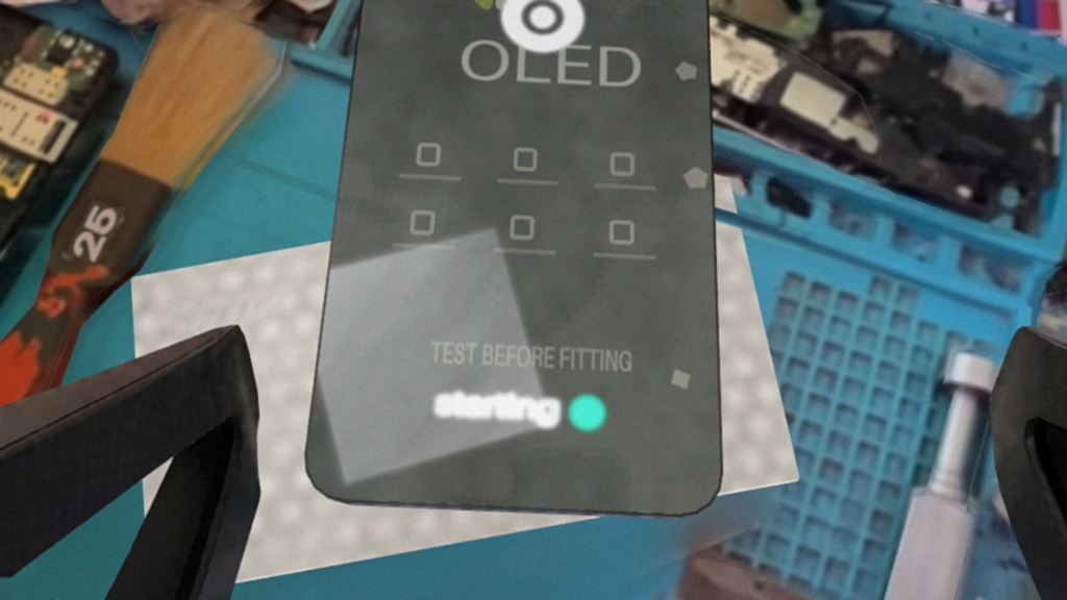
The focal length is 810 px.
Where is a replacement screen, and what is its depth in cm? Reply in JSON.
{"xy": [543, 334], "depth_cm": 15.0}
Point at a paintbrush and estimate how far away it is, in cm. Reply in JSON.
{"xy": [197, 94], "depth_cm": 25.0}
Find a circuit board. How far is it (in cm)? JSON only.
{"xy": [815, 106], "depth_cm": 24.5}
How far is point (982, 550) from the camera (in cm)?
21.8
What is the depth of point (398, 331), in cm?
14.9
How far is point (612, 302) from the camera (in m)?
0.152
